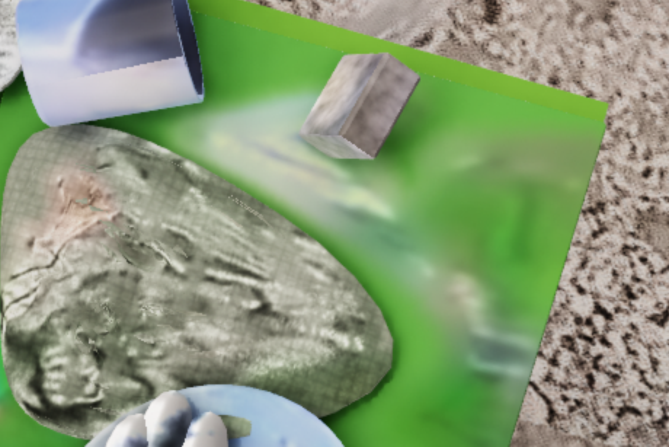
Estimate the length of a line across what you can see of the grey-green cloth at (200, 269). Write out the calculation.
Actual span ≈ 21.0 cm
Edge pixels: (0, 289), (335, 257)
Apparent span = √((335 - 0)² + (289 - 257)²) = 337 px
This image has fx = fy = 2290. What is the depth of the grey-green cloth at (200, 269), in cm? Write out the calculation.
Distance = focal length × actual span / apparent span = 2290 × 21.0 / 337 = 142.7 cm
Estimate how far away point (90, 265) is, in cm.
142.1
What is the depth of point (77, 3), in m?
1.42
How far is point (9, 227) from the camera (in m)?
1.44
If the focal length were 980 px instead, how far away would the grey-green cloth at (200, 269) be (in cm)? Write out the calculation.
Distance = focal length × actual span / apparent span = 980 × 21.0 / 337 = 61.1 cm
